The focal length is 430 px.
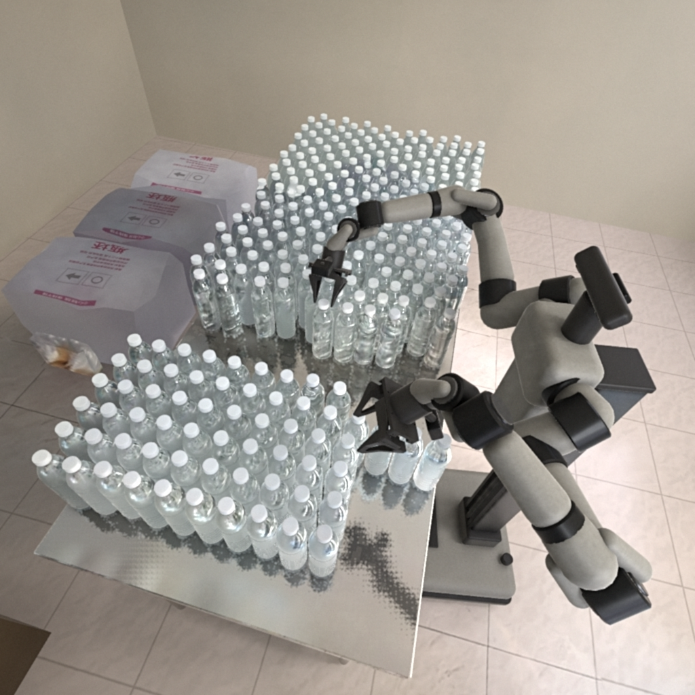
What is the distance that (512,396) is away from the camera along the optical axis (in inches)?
39.15

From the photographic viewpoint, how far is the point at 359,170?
1568 millimetres

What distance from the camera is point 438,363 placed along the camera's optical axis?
1250 millimetres

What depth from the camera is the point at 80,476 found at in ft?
2.683

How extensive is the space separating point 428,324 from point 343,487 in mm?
525

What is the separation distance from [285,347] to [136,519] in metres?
0.580

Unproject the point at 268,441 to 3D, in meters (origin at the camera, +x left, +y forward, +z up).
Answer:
(0.168, 0.913, -0.200)

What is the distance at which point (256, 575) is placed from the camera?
0.891 metres

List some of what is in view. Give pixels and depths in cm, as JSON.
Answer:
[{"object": "water bottle", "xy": [323, 319], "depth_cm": 113.3}]

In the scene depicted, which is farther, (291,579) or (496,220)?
(496,220)

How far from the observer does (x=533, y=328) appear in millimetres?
852

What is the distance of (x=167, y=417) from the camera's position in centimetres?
87.7

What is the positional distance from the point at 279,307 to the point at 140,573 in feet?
2.289

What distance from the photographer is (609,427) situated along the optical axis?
74.1 centimetres

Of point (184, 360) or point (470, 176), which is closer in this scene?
point (184, 360)

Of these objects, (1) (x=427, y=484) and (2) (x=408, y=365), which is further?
(2) (x=408, y=365)

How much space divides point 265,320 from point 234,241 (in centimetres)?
32.3

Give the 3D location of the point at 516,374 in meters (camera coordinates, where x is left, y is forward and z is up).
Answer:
(-0.386, 0.983, -0.061)
